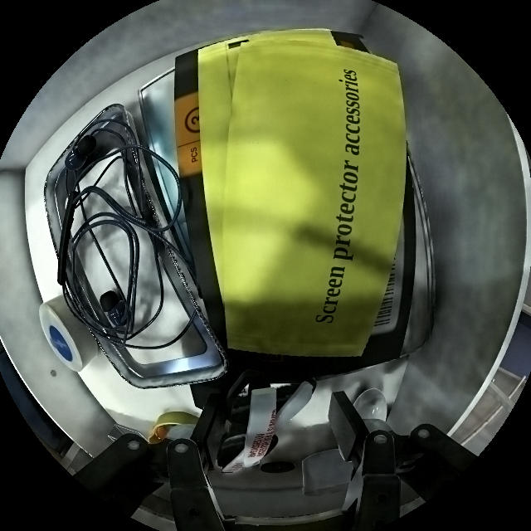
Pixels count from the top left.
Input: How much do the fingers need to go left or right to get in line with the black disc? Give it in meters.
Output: Right: 0.009 metres.
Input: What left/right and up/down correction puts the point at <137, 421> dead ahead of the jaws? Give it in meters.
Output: Left: 0.133 metres, down: 0.074 metres.
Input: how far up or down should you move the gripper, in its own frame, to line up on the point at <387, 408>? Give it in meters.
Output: Down: 0.040 metres.
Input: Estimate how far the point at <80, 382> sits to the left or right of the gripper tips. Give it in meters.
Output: Left: 0.199 metres.
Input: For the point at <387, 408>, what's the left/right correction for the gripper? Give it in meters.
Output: Right: 0.095 metres.
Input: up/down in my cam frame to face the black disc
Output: Down.
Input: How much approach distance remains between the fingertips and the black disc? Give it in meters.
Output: Approximately 0.037 metres.
